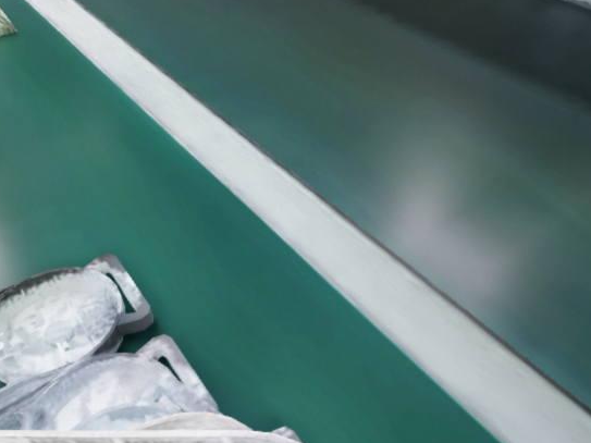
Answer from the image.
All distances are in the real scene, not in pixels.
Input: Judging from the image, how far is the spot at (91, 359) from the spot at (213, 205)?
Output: Around 12.8 centimetres.
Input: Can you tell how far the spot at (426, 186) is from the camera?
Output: Around 35.6 centimetres.
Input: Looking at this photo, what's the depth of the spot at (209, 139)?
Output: Around 39.6 centimetres.
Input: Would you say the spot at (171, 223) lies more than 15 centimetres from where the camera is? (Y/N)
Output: Y.
